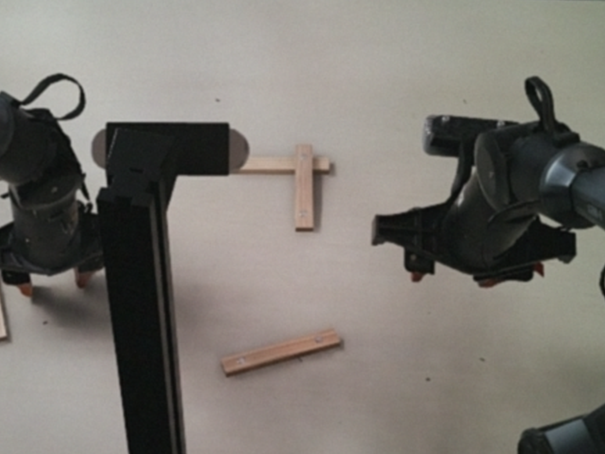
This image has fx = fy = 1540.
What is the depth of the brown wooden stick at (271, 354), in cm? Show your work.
Real size ≈ 11.1 cm
Opposite edges: (222, 368), (338, 336)
Size in the image = √((338 - 222)² + (368 - 336)²) = 120 px
Depth = focal length · real size / size in the image = 1540 · 11.1 / 120 = 142.4 cm
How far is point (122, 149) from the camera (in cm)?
85.5
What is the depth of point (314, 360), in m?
1.401
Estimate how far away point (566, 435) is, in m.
1.081
